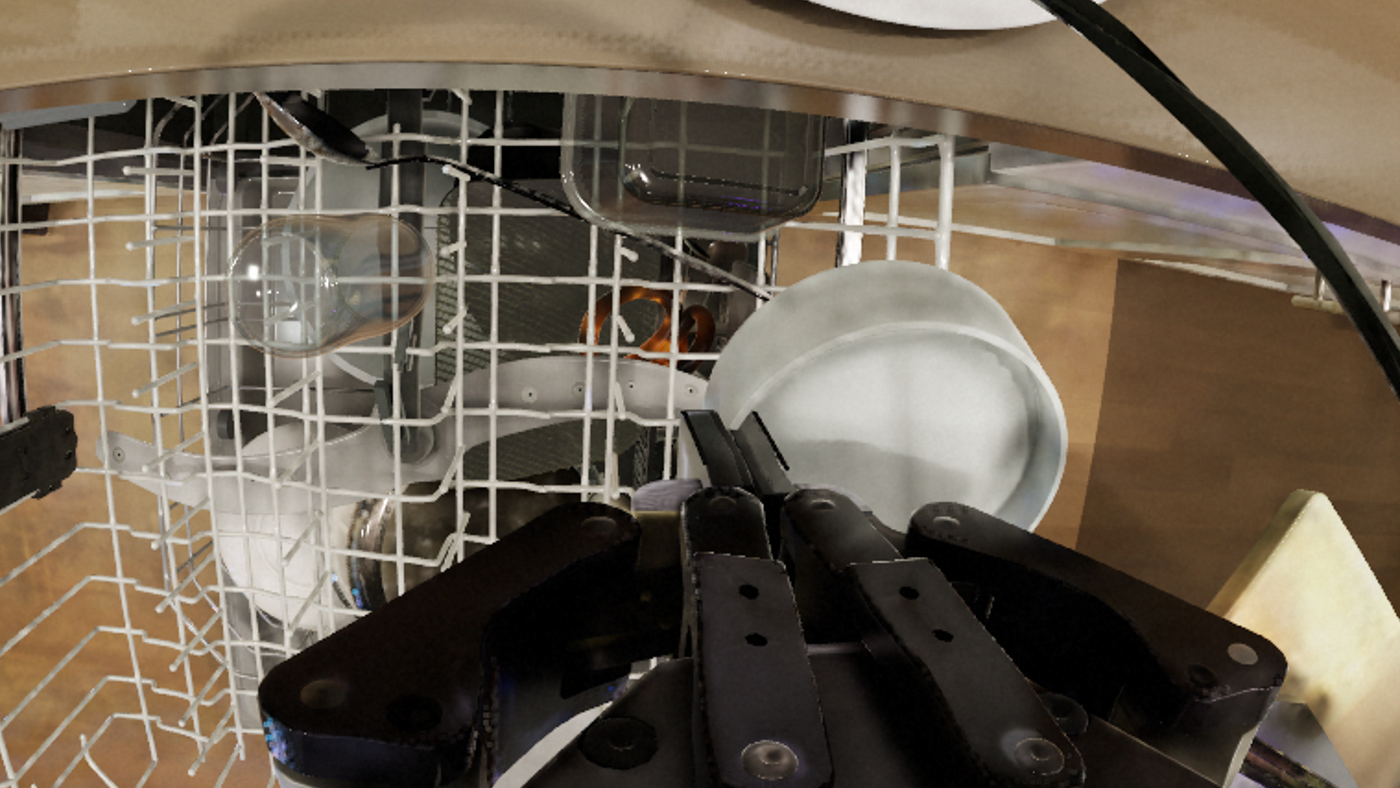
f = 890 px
Prompt: Could a parallel gripper set to 0.03 m close around the tumbler?
Response: nope

Prompt: Next: the dark utensil at 316,122 or the tumbler, which is closer to the camera? Tell me briefly.
Response: The tumbler, it seems.

Prompt: Distance between the dark utensil at 316,122 and the tumbler at 321,275 please
No need to be exact. Tell me briefly.
Response: It comes to 0.15 m.

